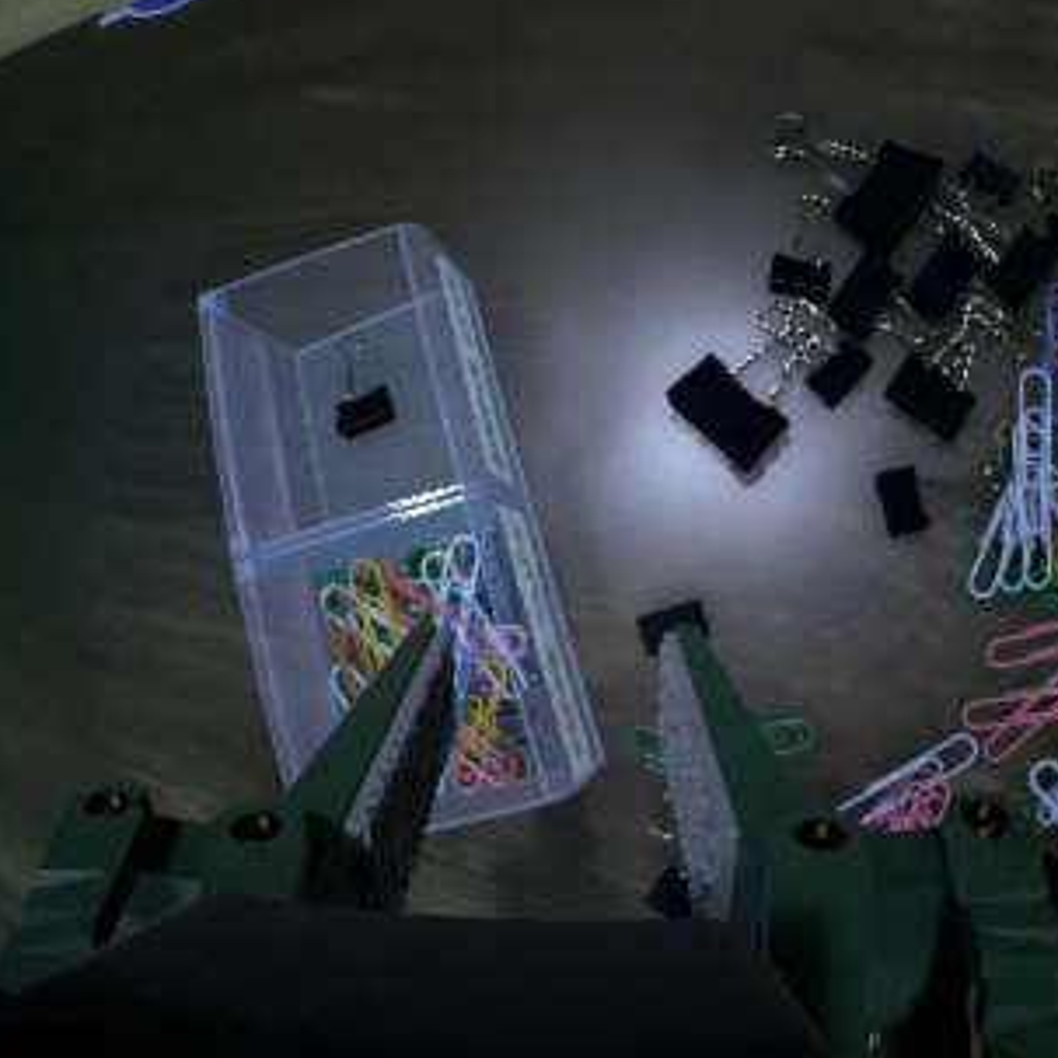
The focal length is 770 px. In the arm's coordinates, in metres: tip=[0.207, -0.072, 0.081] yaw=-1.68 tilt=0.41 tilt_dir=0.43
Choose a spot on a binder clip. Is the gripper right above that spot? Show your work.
Binder clip: pixel (867, 302)
Spot straight below the gripper: (619, 660)
Error right in the image ~ 0.079 m
Error up in the image ~ 0.104 m
Image right, in the arm's axes = (cos(yaw), sin(yaw)) = (cos(-1.68), sin(-1.68)) = (-0.109, -0.994)
Image up, in the arm's axes = (-sin(yaw), cos(yaw)) = (0.994, -0.109)
Move = error right * image right + error up * image up = 0.079 * (-0.109, -0.994) + 0.104 * (0.994, -0.109) = (0.095, -0.090) m
New position = tip + move = (0.207, -0.072) + (0.095, -0.090) = (0.302, -0.162) m
Distance to move = sqrt(0.095**2 + (-0.090)**2) = 0.131 m
Lined up (within 0.02 m)? 0.131 >= 0.02, so no
